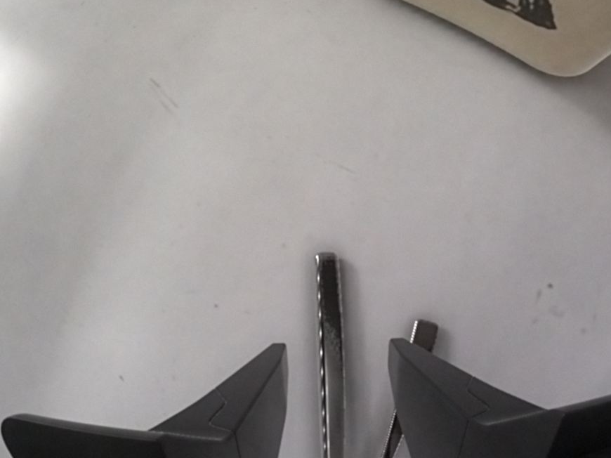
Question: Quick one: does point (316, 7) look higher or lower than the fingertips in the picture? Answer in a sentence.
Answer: Point (316, 7) is higher in the picture.

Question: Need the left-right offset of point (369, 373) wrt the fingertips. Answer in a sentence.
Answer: The sideways correction needed to align the end effector with point (369, 373) is 0.7 inches right.

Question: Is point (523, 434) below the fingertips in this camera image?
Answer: Yes.

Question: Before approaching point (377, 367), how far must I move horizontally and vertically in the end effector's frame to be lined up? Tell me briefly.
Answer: Shift 0.8 inches right and 1.1 inches down.

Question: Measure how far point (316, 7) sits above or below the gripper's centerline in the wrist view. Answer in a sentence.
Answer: On the wrist cam picture, point (316, 7) is away from where the fingers aim, vertically, by 5.6 inches up.

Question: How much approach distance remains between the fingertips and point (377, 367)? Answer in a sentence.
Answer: In the gripper's forward direction, the gap from the tips to point (377, 367) measures 1.5 inches.

